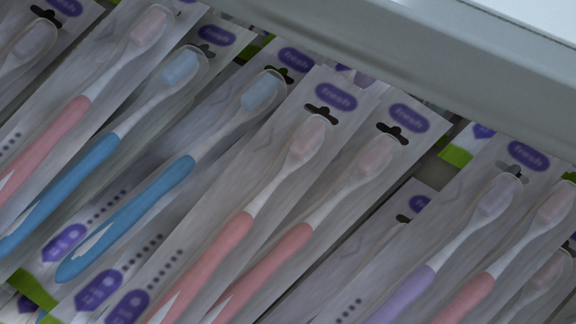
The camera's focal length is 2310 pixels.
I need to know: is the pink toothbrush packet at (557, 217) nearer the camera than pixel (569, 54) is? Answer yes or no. no
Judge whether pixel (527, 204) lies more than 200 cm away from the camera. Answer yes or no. no
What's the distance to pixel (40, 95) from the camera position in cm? Close to 134 cm.
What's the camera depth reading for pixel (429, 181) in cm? The depth is 133 cm.
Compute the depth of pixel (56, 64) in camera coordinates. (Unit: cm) Somewhere near 140 cm.
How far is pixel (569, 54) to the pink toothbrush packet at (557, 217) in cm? Around 44 cm.
